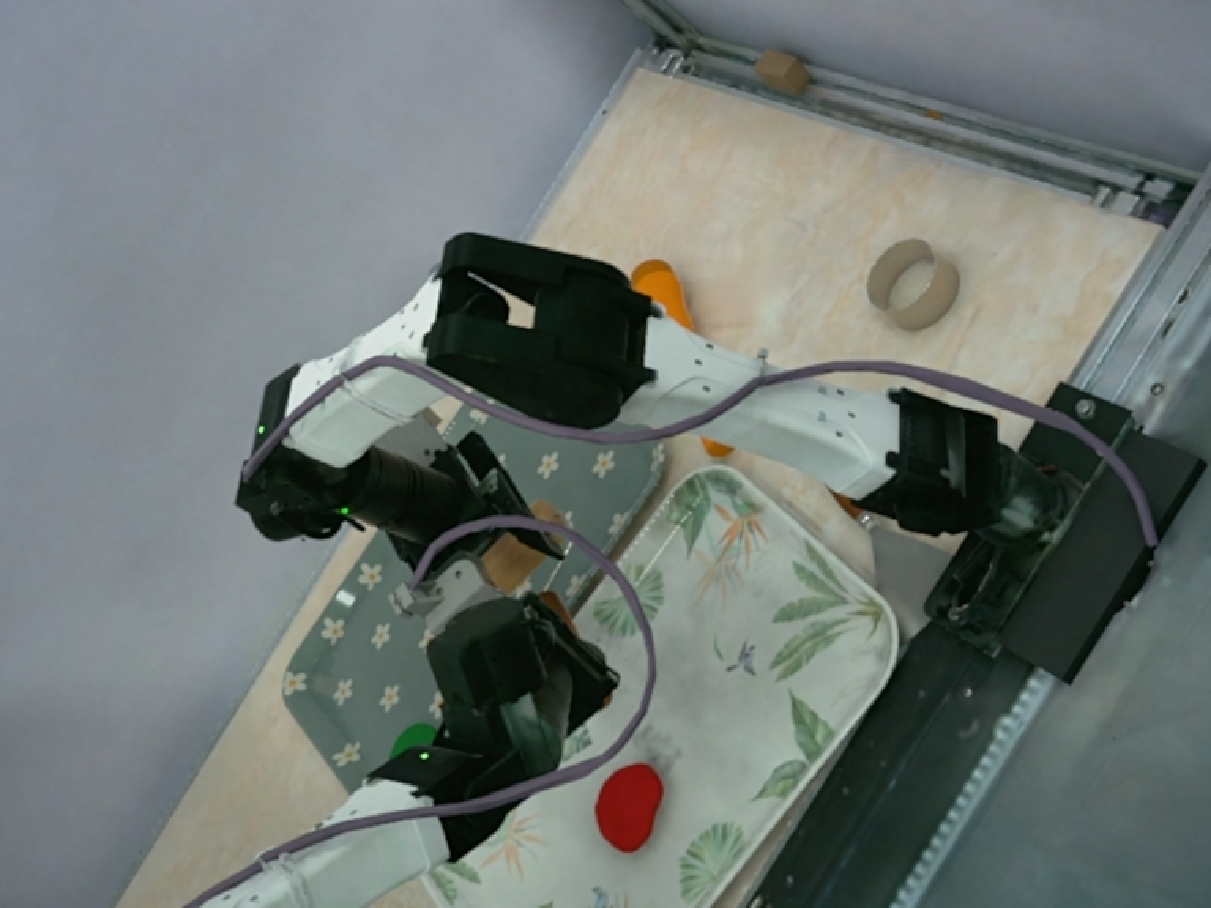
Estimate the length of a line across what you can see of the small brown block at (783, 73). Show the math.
True size ≈ 5.5 cm
Opposite edges: (761, 56), (803, 88)
Apparent size = √((803 − 761)² + (88 − 56)²) = 53 px
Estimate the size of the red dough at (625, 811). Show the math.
True size ≈ 7.0 cm
Opposite edges: (615, 848), (639, 763)
Apparent size = √((639 − 615)² + (848 − 763)²) = 88 px
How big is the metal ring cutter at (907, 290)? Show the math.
True size ≈ 6.8 cm
Opposite edges: (883, 315), (942, 255)
Apparent size = √((942 − 883)² + (315 − 255)²) = 84 px
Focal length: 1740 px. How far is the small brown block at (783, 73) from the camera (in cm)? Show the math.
Distance from the camera = focal length × true size / apparent size = 1740 × 5.5 / 53 = 180.6 cm
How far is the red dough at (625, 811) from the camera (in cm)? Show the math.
Distance from the camera = focal length × true size / apparent size = 1740 × 7.0 / 88 = 138.4 cm
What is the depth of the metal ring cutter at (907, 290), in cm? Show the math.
Distance from the camera = focal length × true size / apparent size = 1740 × 6.8 / 84 = 140.9 cm
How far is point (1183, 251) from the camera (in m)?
1.30
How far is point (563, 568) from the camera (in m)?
1.60
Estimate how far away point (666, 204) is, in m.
1.73
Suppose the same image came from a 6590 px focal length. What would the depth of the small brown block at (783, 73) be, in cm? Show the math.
Distance from the camera = focal length × true size / apparent size = 6590 × 5.5 / 53 = 683.9 cm
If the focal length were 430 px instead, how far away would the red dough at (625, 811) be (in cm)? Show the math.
Distance from the camera = focal length × true size / apparent size = 430 × 7.0 / 88 = 34.2 cm
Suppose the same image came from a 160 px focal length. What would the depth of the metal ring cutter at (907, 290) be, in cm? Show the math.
Distance from the camera = focal length × true size / apparent size = 160 × 6.8 / 84 = 13.0 cm
